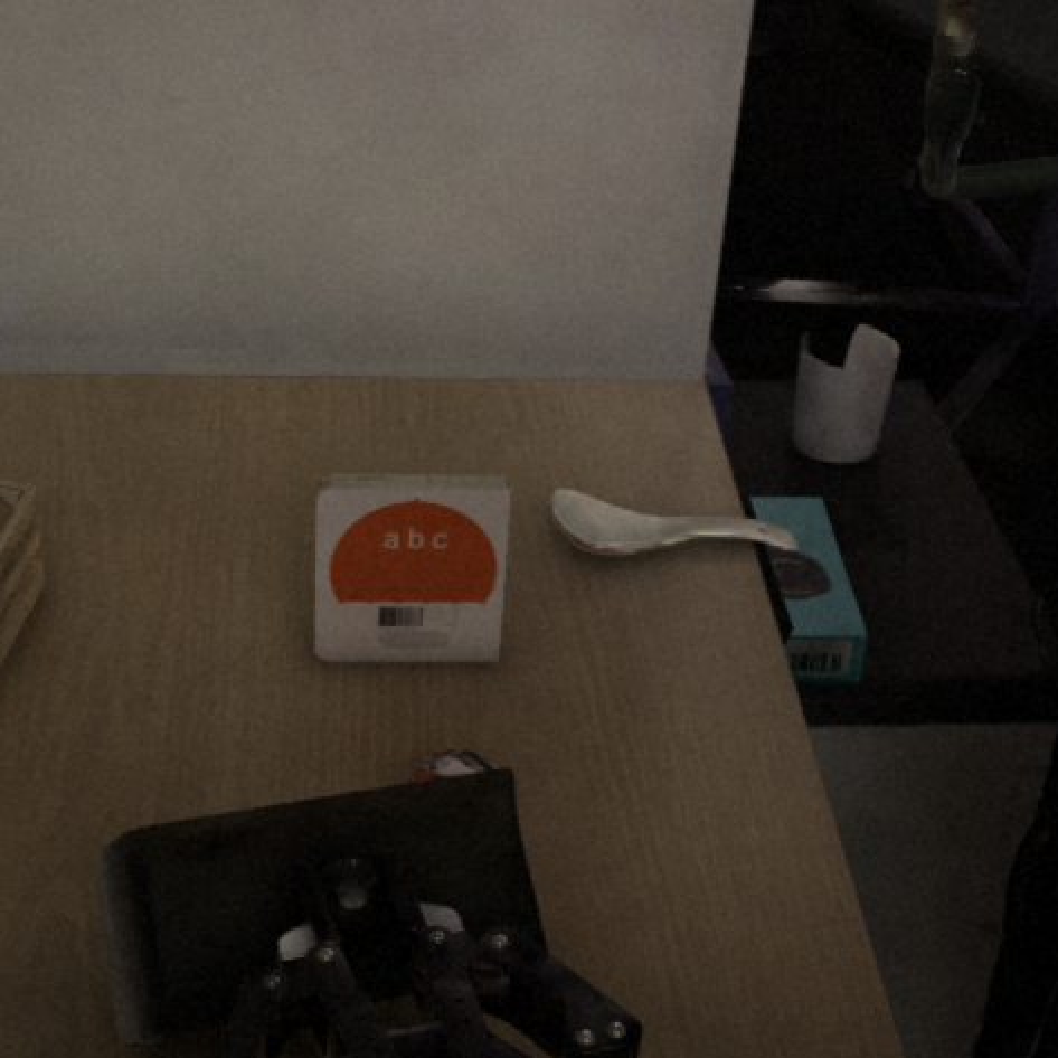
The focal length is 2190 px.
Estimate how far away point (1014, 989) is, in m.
1.42
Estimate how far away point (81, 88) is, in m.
1.29
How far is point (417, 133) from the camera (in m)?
1.30
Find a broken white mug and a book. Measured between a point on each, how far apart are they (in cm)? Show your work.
Broken white mug: at (826, 430), depth: about 162.3 cm
Book: at (374, 533), depth: about 102.7 cm
Difference across the image: about 35.3 cm
Depth difference = 162.3 - 102.7 = 59.6 cm
Distance = sqrt(difference across the image^2 + depth difference^2) = sqrt(35.3^2 + 59.6^2) = 69.3 cm
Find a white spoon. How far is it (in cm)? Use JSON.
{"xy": [616, 535], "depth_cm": 115.8}
